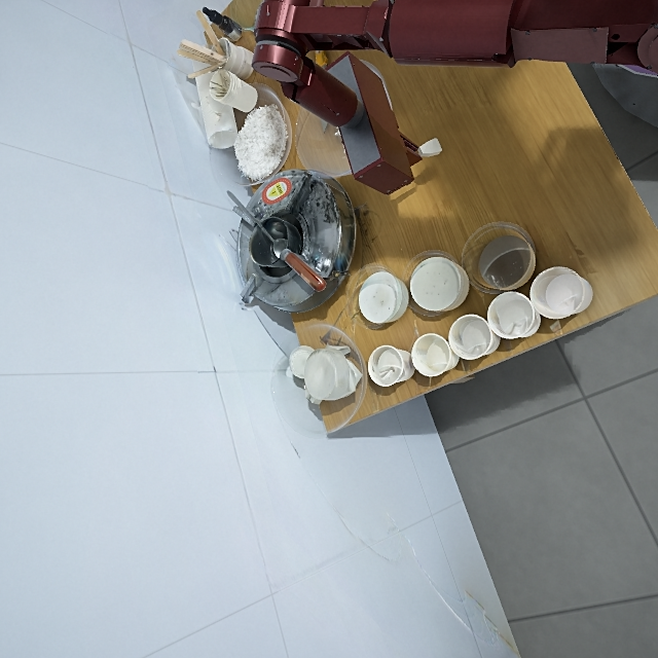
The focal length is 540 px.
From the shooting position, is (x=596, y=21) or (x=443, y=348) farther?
(x=443, y=348)

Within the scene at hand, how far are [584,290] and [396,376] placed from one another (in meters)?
0.306

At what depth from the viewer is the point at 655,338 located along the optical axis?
3.605 feet

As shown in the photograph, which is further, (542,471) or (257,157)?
(542,471)

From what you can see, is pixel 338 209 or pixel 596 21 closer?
pixel 596 21

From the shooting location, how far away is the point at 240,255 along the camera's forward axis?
1.033 meters

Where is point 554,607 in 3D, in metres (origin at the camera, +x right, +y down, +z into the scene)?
(0.494, 0.609, 1.191)

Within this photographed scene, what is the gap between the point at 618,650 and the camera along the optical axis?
111.3cm

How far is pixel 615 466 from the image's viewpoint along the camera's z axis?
113.2 centimetres

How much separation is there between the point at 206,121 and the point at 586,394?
0.991 meters

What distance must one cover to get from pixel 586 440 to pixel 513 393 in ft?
0.597

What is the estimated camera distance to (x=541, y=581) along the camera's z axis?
1.211 metres

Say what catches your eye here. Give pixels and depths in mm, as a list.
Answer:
- clear tub [435, 291]: 817 mm
- white cup [469, 329]: 805 mm

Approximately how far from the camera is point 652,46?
39.7 cm

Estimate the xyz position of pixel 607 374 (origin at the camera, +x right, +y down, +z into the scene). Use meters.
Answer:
(0.587, 0.097, 1.150)

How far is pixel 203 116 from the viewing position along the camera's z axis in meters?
1.148

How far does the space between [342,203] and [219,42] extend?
0.489 metres

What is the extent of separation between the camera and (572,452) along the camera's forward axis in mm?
1184
